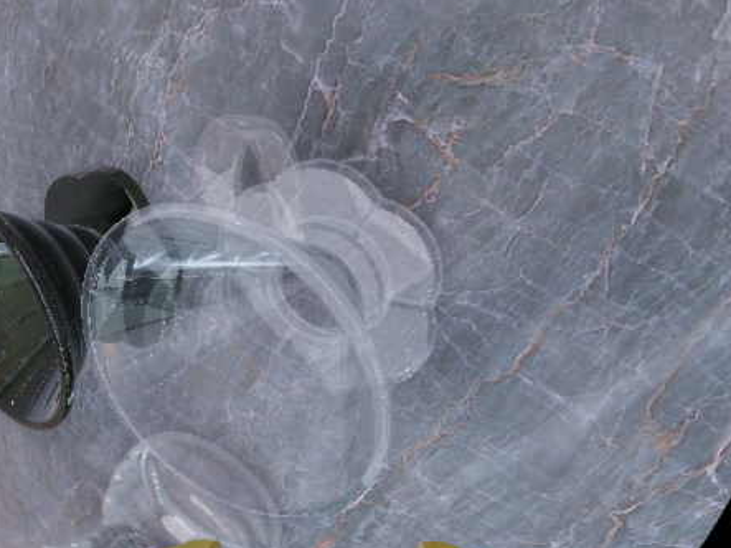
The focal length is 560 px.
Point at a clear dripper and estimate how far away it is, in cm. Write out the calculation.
Position in the image: (223, 329)
Edges: (170, 476), (350, 166)
Size in the image = √((350 − 170)² + (476 − 166)²) = 358 px
True size ≈ 12.5 cm
Distance = focal length × true size / size in the image = 560 × 12.5 / 358 = 19.6 cm
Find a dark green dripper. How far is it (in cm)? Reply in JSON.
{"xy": [14, 344], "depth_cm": 24.1}
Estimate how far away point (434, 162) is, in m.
0.19
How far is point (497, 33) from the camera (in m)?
0.17
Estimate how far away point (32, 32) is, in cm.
25.2
